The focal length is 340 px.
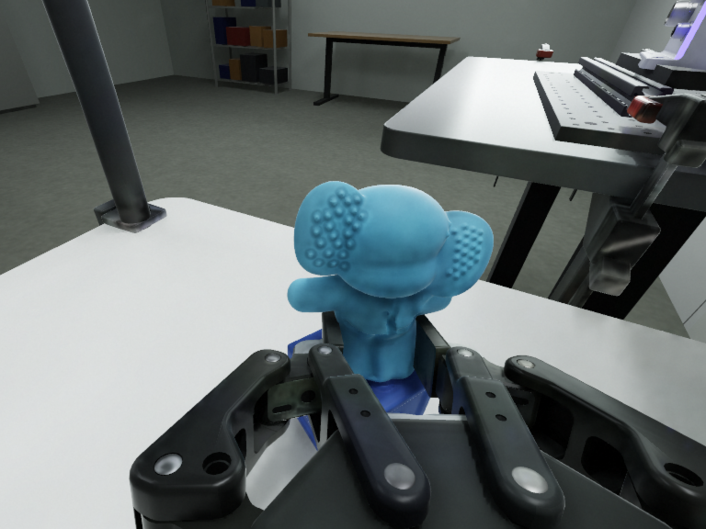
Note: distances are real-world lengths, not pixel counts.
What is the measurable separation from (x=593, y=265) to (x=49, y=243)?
2.02 m

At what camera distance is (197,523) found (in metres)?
0.07

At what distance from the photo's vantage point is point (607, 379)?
0.25m

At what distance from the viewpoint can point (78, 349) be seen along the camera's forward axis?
21.1 centimetres

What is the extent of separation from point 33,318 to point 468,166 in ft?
1.23

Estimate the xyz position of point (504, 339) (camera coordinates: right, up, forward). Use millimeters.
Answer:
(107, -55, 268)

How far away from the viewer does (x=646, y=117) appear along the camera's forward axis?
0.957ft

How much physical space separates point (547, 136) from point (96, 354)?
411mm

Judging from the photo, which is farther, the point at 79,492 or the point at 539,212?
the point at 539,212

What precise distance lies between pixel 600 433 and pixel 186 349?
219 mm

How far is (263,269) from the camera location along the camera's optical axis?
0.995 ft

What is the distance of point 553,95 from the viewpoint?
45.8cm

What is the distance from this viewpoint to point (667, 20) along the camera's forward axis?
427mm

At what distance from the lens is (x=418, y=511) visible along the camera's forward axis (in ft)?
0.21

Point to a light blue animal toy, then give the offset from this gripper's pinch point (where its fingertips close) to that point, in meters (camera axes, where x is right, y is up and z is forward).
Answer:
(392, 285), offset (0.006, 0.024, -0.046)

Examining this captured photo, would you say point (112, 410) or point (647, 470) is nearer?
point (647, 470)

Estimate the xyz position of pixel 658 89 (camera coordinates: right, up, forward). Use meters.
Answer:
(0.273, 0.160, 0.354)

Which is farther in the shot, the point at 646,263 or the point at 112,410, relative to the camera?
the point at 646,263
